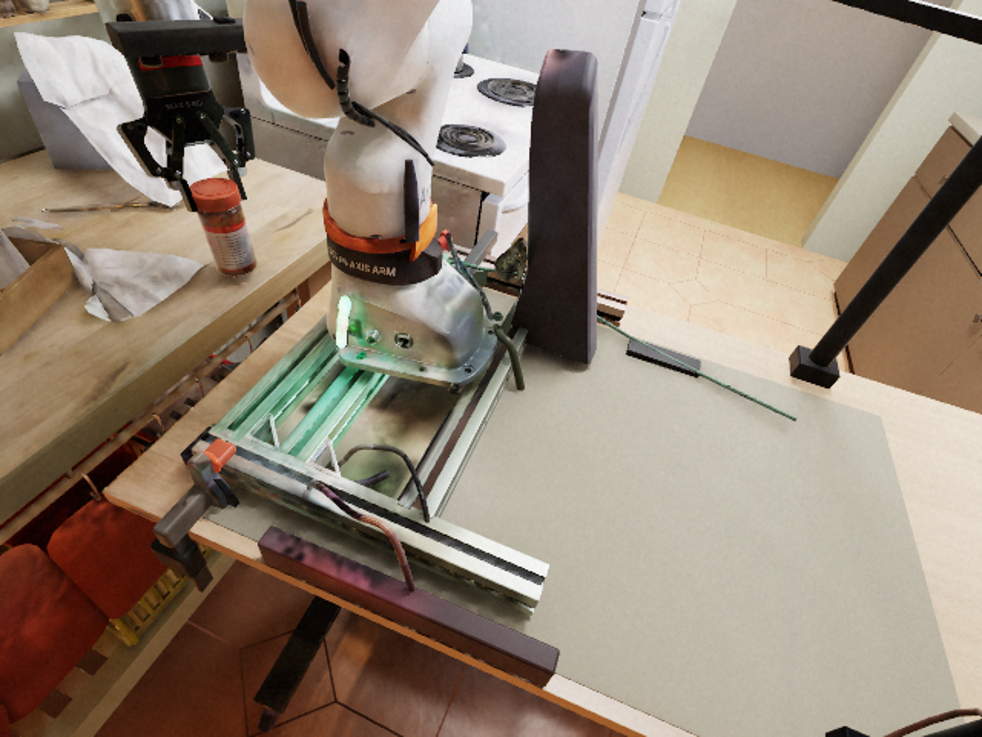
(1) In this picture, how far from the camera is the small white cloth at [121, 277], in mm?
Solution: 678 mm
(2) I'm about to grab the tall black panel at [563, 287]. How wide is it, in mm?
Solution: 84 mm
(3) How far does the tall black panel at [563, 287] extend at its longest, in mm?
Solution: 370 mm
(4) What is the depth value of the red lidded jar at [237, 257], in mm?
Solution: 682 mm
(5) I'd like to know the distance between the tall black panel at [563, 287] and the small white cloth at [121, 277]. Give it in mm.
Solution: 577 mm
